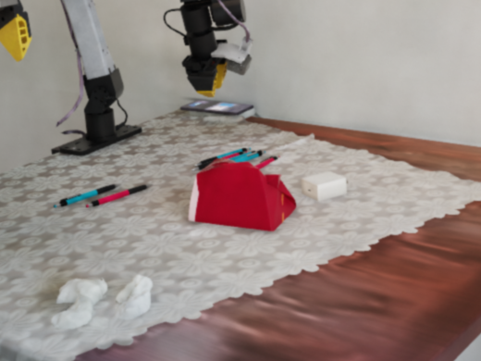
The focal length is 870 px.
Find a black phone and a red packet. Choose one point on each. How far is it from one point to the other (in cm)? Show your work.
Black phone: at (198, 105), depth: about 204.6 cm
Red packet: at (248, 196), depth: about 136.6 cm
Difference across the image: about 18.8 cm
Depth difference = 204.6 - 136.6 = 68.0 cm
Straight-line distance = sqrt(difference across the image^2 + depth difference^2) = sqrt(18.8^2 + 68.0^2) = 70.6 cm
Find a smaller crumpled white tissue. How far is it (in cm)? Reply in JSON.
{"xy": [134, 292], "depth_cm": 113.9}
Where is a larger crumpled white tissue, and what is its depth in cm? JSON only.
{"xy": [69, 318], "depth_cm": 109.1}
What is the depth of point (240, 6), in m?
1.731
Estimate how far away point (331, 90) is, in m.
1.874
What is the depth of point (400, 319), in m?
1.047
